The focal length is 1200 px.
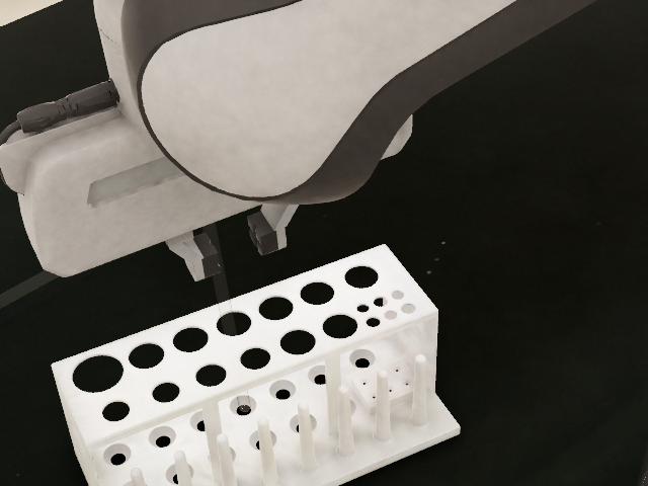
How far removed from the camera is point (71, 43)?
1146mm

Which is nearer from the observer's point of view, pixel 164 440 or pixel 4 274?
pixel 164 440

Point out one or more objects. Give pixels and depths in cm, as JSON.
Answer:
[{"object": "white test tube rack", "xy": [373, 434], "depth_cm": 76.9}]

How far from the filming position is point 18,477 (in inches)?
30.11

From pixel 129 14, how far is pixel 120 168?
166 millimetres

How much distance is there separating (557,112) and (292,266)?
11.52 inches

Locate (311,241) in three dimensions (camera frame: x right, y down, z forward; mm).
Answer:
(-10, -1, 923)

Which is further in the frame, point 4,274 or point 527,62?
point 527,62

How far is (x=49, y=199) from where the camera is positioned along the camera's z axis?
1.787 feet

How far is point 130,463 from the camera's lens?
29.89 inches

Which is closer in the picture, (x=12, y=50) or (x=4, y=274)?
(x=4, y=274)

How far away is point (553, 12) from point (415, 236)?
0.596m

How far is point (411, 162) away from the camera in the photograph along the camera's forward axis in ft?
3.252

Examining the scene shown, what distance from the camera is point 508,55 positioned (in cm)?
110.5

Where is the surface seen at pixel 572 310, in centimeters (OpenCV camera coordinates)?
(17.8, 4.8, 85.8)

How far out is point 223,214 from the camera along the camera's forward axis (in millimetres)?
600

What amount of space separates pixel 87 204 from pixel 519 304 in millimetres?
401

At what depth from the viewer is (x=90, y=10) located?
1189mm
